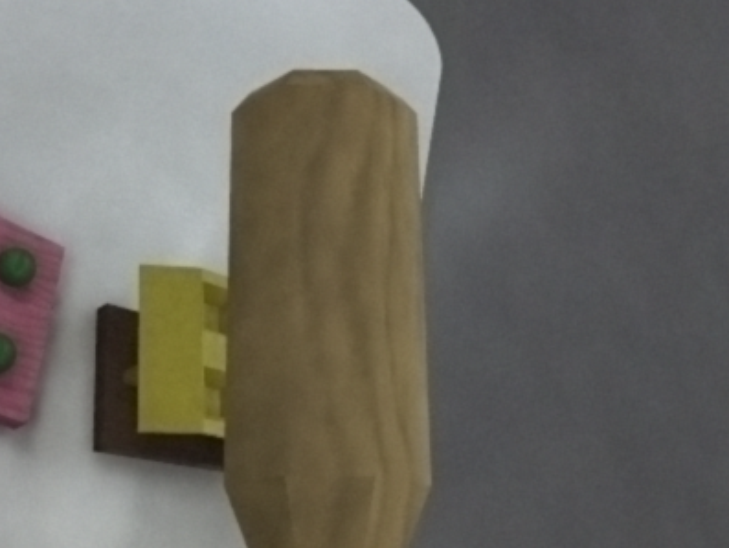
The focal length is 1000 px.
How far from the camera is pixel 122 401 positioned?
0.452 m

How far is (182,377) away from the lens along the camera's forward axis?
1.378 ft

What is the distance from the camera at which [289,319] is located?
90 mm

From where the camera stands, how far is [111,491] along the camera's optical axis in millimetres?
443

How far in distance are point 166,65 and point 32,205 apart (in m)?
0.138

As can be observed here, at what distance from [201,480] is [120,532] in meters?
0.055

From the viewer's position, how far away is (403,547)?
8.9 centimetres

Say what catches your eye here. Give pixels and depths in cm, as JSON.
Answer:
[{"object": "crank handle", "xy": [357, 306], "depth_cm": 9.1}]

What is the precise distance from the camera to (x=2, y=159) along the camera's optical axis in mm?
461

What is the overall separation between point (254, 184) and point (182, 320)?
1.120ft

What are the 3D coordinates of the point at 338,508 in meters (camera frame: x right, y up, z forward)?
(-0.002, -0.020, 0.085)

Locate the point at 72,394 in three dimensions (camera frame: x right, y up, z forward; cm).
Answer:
(-13.3, -5.5, 44.6)

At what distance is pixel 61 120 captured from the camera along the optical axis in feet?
1.623

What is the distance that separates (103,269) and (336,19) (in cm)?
30.3

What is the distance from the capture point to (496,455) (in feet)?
6.666
